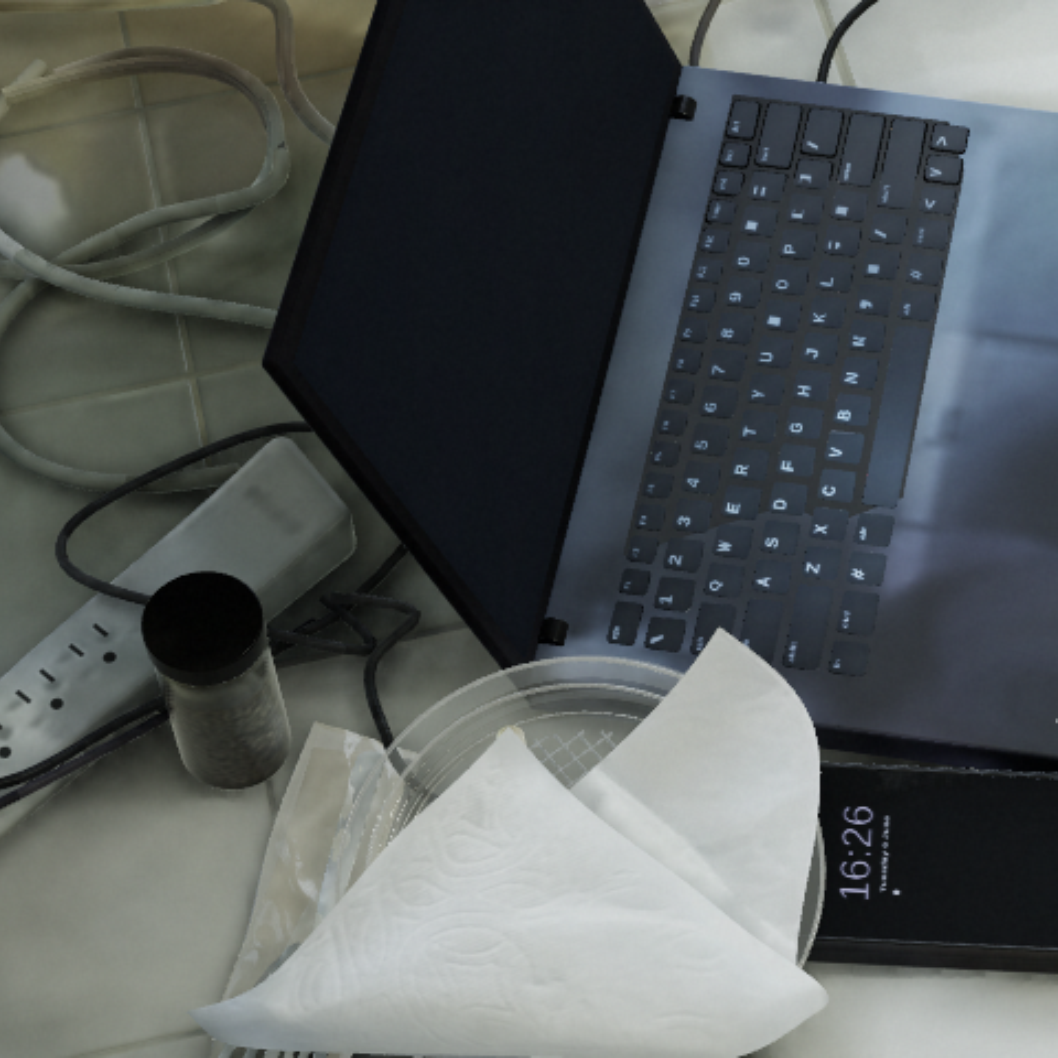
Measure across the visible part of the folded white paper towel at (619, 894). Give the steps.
True size ≈ 21.8 cm
Edges: (289, 1051), (819, 800)
Size in pixels = √((819 − 289)² + (1051 − 800)²) = 586 px
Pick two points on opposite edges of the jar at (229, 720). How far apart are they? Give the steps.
True size ≈ 4.3 cm
Edges: (174, 735), (284, 707)
Size in pixels = √((284 − 174)² + (735 − 707)²) = 114 px
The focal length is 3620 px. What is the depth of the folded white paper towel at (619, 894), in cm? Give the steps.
Distance = focal length × true size / size in pixels = 3620 × 21.8 / 586 = 134.7 cm
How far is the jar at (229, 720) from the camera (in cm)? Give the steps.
Distance = focal length × true size / size in pixels = 3620 × 4.3 / 114 = 136.5 cm
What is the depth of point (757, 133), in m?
1.578
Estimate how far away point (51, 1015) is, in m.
1.366
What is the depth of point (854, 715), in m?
1.417
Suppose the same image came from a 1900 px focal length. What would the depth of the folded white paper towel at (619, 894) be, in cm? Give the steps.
Distance = focal length × true size / size in pixels = 1900 × 21.8 / 586 = 70.7 cm
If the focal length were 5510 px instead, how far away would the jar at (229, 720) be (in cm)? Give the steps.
Distance = focal length × true size / size in pixels = 5510 × 4.3 / 114 = 207.8 cm
